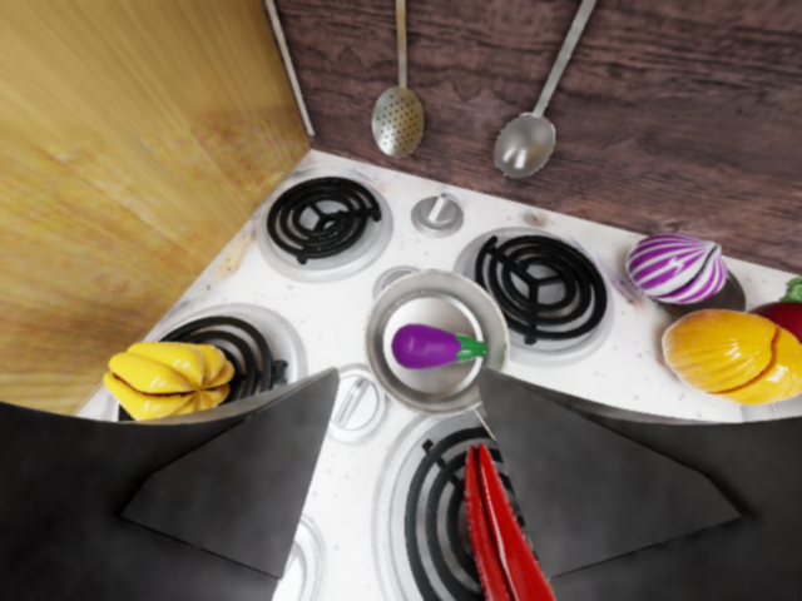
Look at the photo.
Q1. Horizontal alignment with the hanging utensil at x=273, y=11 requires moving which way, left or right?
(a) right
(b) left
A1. b

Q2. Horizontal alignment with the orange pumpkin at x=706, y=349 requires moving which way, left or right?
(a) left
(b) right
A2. b

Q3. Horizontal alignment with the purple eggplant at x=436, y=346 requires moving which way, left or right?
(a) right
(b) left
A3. a

